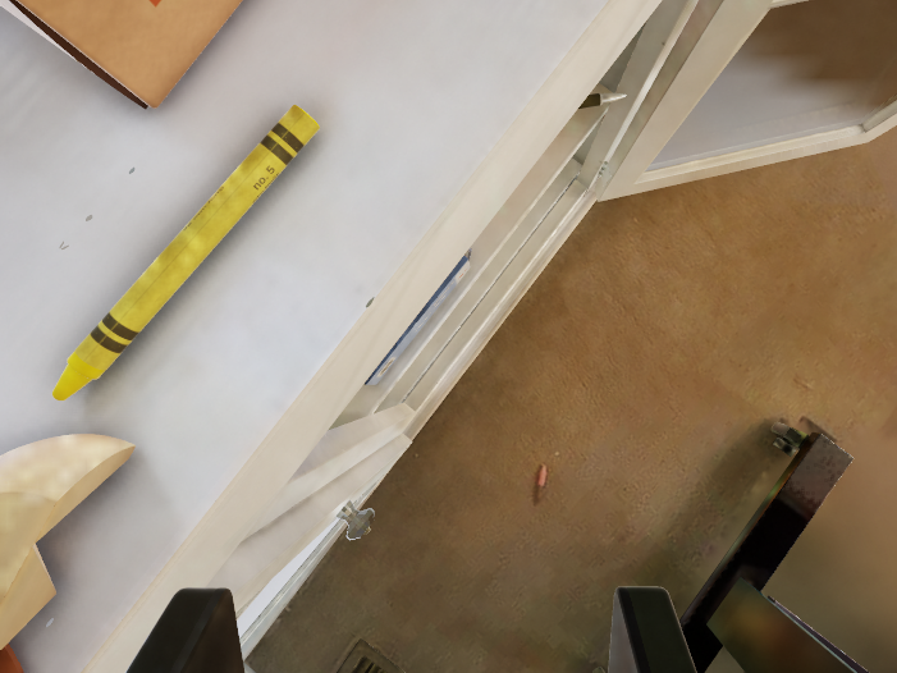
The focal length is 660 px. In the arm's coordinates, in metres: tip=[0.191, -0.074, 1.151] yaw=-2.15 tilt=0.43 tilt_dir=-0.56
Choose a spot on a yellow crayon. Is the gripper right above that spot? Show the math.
Yellow crayon: pixel (131, 323)
Spot straight below the gripper: (489, 392)
Error right in the image ~ -0.076 m
Error up in the image ~ 0.049 m
Image right, in the arm's axes = (cos(yaw), sin(yaw)) = (cos(-2.15), sin(-2.15)) = (-0.547, -0.837)
Image up, in the arm's axes = (-sin(yaw), cos(yaw)) = (0.837, -0.547)
Move = error right * image right + error up * image up = -0.076 * (-0.547, -0.837) + 0.049 * (0.837, -0.547) = (0.083, 0.037) m
Target = tip + move = (0.191, -0.074) + (0.083, 0.037) = (0.274, -0.037) m
Distance to move = sqrt(0.083**2 + 0.037**2) = 0.091 m
Lined up (within 0.02 m)? 0.091 >= 0.02, so no
